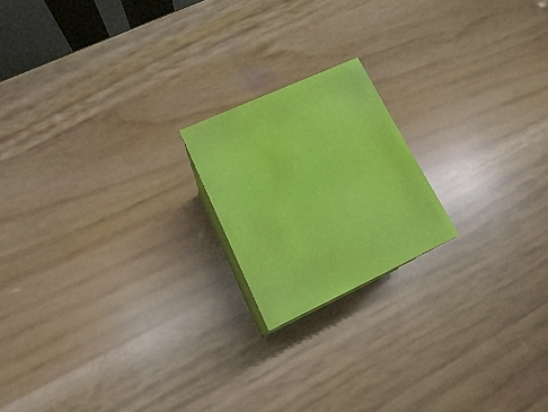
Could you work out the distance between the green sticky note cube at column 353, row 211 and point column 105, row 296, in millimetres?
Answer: 92 mm
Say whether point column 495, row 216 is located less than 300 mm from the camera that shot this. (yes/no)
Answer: Yes
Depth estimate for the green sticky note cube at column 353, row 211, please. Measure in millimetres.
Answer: 127 mm
